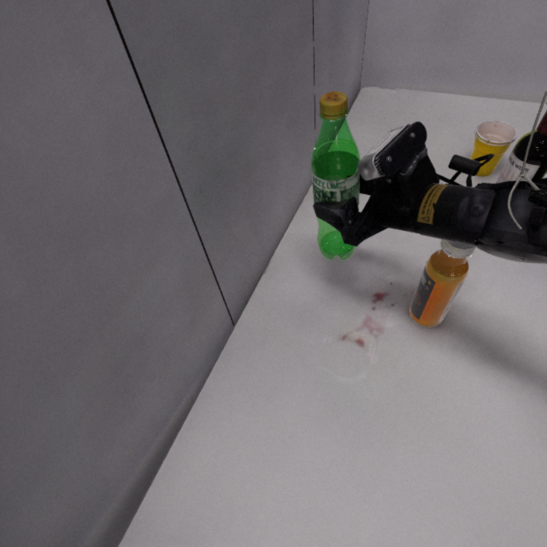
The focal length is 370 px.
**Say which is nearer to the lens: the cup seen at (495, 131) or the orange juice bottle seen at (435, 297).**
the orange juice bottle

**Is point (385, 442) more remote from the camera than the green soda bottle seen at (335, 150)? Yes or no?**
yes

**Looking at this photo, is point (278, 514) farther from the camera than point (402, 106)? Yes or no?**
no

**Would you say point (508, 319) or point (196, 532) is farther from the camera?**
point (508, 319)

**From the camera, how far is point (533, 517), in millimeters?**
428 millimeters

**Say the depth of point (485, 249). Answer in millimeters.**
345 millimeters

